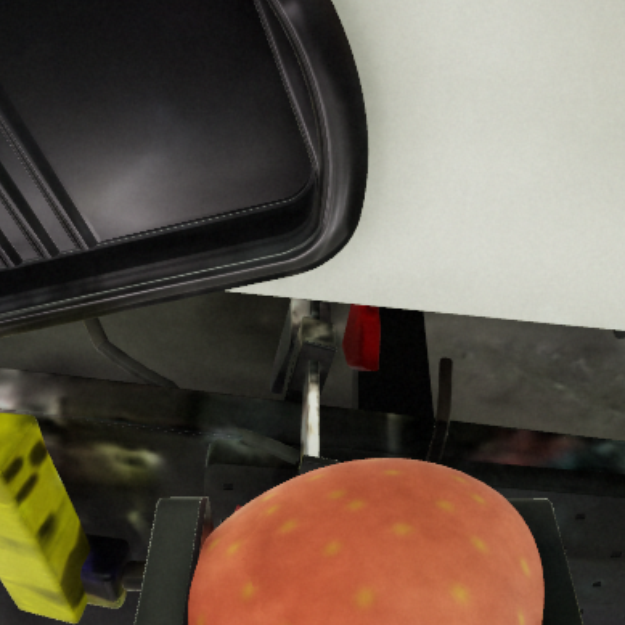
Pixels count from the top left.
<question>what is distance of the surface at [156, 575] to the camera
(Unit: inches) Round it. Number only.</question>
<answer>4</answer>
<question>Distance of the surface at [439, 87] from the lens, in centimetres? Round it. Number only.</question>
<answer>28</answer>
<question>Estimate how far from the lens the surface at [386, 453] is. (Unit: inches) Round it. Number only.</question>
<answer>14</answer>
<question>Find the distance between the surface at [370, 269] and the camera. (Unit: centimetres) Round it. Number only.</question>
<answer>33</answer>
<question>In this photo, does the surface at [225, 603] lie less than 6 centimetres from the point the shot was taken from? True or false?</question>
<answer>false</answer>
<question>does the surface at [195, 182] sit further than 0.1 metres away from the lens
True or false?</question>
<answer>true</answer>
